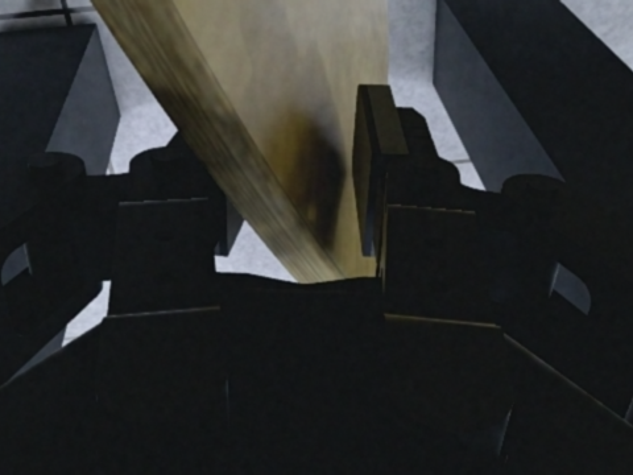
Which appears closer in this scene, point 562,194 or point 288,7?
point 562,194

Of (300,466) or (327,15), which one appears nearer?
(300,466)

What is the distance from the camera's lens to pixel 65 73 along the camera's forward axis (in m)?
0.819

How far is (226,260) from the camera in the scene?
121.3cm

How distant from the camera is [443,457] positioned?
0.062 metres

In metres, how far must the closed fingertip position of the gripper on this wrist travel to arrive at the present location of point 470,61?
0.725

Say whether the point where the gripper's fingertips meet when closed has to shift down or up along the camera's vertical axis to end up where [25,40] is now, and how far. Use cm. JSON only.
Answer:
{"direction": "up", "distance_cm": 23.3}

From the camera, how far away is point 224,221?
129 mm

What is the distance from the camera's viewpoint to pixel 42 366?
7.7 centimetres

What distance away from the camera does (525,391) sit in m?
0.077

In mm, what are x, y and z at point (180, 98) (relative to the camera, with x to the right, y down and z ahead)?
(-18, -18, 92)

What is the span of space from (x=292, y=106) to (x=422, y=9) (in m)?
0.903

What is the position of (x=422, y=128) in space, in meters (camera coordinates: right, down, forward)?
(0.022, -0.022, 0.144)

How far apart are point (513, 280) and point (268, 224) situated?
0.041 m

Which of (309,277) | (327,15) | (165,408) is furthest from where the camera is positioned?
(327,15)

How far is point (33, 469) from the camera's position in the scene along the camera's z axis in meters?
0.065

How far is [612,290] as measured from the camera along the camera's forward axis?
9.6 centimetres

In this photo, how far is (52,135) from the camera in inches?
27.77

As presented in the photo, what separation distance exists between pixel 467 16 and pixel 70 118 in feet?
1.611

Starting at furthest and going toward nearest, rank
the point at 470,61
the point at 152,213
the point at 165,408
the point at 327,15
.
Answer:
the point at 470,61 → the point at 327,15 → the point at 152,213 → the point at 165,408

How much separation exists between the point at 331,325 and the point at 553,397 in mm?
26

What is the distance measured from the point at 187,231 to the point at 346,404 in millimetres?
31

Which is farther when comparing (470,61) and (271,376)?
(470,61)

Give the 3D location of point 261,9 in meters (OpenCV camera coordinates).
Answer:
(-0.010, -0.040, 0.124)

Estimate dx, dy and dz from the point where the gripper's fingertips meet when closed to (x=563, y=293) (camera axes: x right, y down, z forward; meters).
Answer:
(0.218, 0.071, 0.463)

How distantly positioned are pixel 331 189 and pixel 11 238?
0.067 meters

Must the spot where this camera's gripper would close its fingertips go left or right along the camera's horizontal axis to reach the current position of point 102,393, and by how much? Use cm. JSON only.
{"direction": "left", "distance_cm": 1.7}
